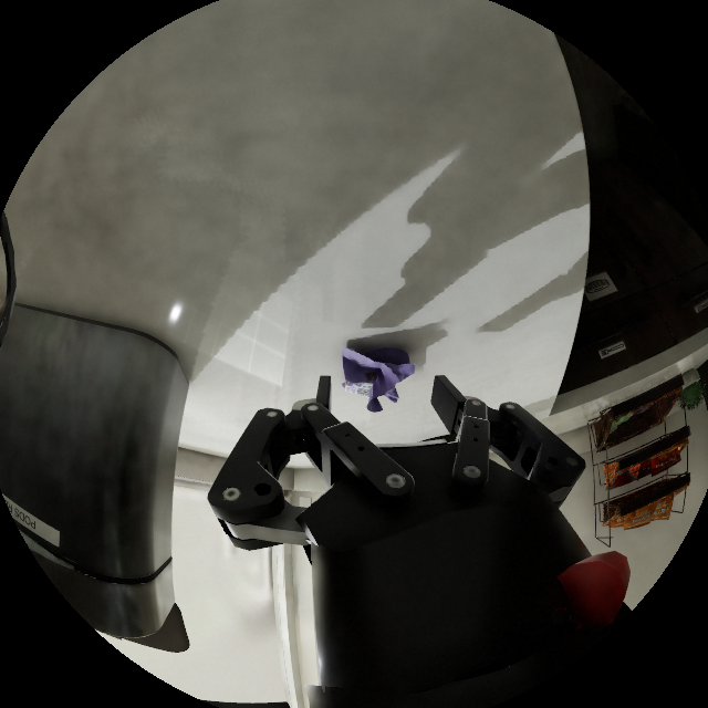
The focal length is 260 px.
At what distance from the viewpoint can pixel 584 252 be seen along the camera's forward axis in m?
0.089

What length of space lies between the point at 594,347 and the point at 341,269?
0.607 m

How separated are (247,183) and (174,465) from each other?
223 millimetres

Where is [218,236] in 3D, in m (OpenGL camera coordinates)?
(-0.055, 0.048, -0.089)

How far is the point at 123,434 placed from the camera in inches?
4.37

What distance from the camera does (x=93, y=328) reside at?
0.397ft

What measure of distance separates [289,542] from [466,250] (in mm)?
130

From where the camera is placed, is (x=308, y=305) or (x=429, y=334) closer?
(x=308, y=305)

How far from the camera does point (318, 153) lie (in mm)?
64

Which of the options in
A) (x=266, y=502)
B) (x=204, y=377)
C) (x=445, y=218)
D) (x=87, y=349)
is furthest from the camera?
(x=204, y=377)

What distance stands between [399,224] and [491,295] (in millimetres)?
69

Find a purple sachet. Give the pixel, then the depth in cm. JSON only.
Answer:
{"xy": [374, 379], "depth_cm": 17.0}

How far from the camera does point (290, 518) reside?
0.222 ft

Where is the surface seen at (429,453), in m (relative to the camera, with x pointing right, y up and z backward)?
(0.029, -0.038, -0.093)

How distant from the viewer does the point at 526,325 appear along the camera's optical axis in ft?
0.486

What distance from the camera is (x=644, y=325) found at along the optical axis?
1.041 ft

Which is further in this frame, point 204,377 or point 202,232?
point 204,377

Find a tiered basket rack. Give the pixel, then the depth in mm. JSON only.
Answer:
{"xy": [626, 407], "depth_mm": 411}

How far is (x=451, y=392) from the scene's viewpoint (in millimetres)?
140
